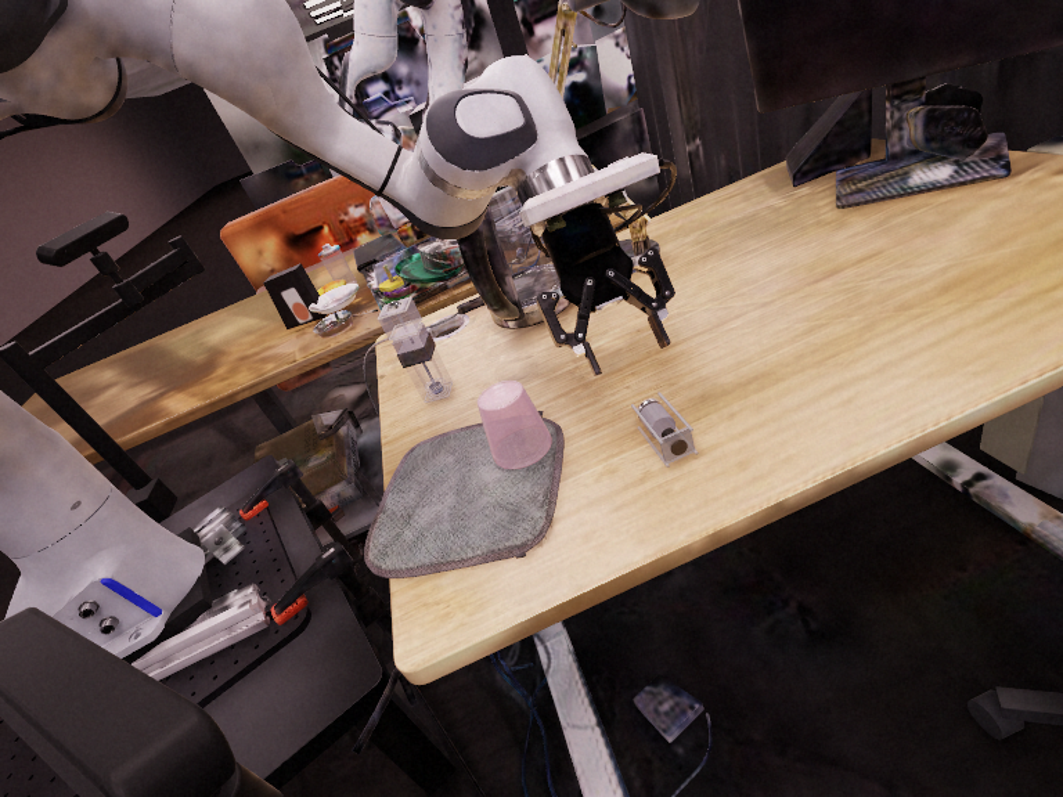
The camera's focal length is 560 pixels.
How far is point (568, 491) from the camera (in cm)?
59.5
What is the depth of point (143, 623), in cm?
62.9
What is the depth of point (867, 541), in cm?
123.3
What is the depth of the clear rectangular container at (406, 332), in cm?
82.2
